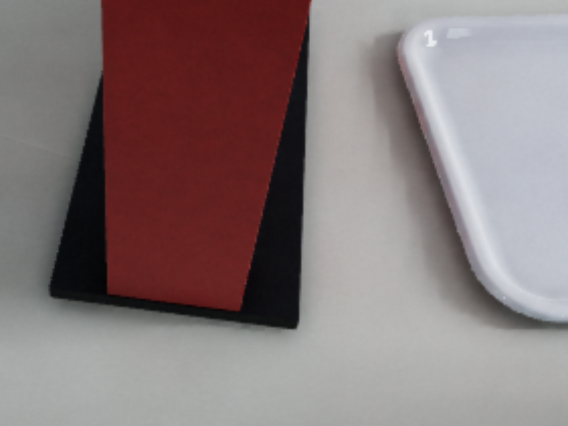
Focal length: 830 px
**Question:** Estimate depth: the surface at (534, 263). Use cm. Number only.
**Answer:** 41.0

**Question:** How far is the surface at (172, 223) from me, looking through this camera, in cm? Number only.
**Answer:** 31.2

**Question:** How far into the scene is the surface at (128, 281), counting from the camera, in cm? Number only.
**Answer:** 34.6

**Question:** How much larger is the depth of the surface at (370, 9) than that of the surface at (342, 257), in cm? Number only.
**Answer:** 11.4

**Question:** Give me the depth of the surface at (69, 160). Use cm. Number only.
**Answer:** 40.7

